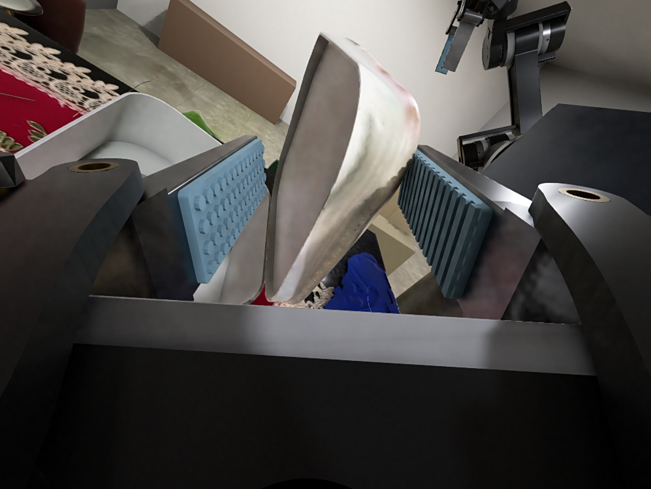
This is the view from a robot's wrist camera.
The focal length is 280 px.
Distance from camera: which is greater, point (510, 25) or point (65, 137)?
Point (510, 25)
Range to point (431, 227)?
About 74 millimeters
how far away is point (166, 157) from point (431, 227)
About 271 millimeters
